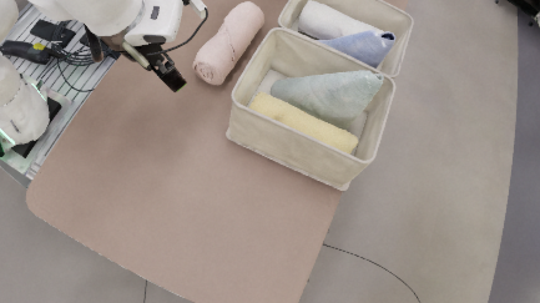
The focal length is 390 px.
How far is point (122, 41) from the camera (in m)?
0.487
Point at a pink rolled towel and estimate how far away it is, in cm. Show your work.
Location: (207, 66)
Endpoints: (217, 33), (243, 52)
Span in pixels = √((243 - 217)² + (52 - 33)²) = 32 px
Actual span ≈ 7.3 cm
Depth = focal length × actual span / span in pixels = 390 × 7.3 / 32 = 89.0 cm
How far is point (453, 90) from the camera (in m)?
2.185
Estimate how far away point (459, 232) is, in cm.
180.1
